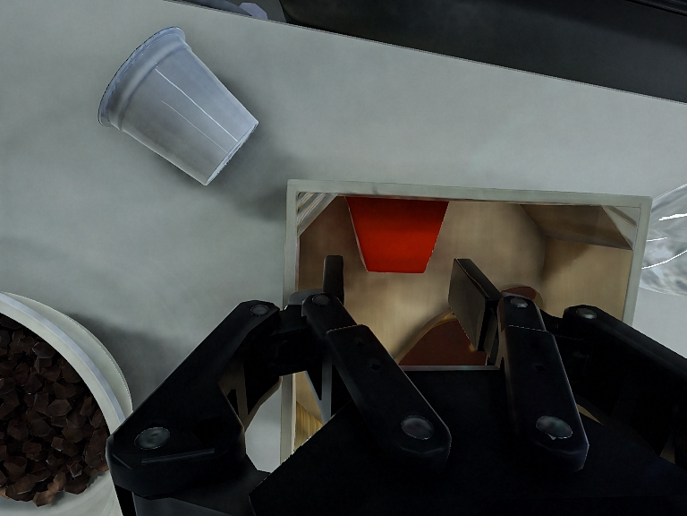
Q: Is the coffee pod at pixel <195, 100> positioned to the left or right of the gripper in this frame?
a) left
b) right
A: a
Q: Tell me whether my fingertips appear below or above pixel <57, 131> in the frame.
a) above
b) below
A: b
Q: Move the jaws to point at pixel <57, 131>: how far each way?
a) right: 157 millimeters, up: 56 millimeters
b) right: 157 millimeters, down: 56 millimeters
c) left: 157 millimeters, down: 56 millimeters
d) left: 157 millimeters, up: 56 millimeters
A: d
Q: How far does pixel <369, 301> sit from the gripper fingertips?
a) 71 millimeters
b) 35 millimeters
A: b
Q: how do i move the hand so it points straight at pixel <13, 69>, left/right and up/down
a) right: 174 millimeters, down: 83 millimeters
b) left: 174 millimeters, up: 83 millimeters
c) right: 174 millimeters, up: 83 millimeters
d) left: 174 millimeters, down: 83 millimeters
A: b
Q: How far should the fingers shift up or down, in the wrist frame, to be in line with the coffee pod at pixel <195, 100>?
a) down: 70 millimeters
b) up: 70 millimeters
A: b
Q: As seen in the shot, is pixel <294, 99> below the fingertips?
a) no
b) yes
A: a
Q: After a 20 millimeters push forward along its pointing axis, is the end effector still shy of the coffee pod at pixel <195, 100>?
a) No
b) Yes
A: a
